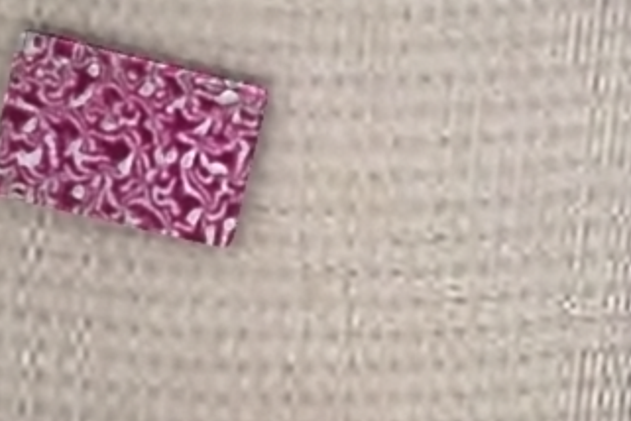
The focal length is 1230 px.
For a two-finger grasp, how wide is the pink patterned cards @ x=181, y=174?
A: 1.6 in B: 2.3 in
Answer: B
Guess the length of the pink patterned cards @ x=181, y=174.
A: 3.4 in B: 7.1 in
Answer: A
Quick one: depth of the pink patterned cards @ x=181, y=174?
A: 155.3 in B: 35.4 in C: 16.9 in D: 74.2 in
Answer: C
